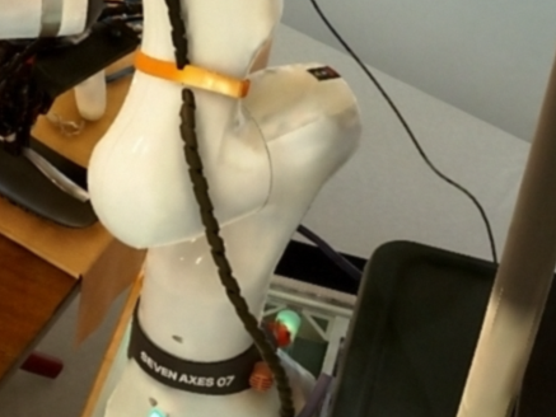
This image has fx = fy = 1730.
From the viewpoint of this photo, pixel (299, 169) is 1.42 m away.
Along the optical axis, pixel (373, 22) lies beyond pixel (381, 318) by 2.16 m.
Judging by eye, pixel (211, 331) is 1.49 m from the camera.
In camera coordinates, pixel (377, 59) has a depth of 3.64 m.
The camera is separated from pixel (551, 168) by 1.01 m.
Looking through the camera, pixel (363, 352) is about 1.55 m away.
